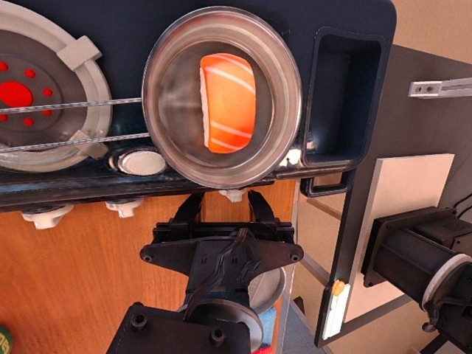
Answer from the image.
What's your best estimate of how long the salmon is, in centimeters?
Judging from the image, the salmon is about 5.6 cm long.

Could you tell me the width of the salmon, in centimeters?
For the salmon, the width is 3.4 cm.

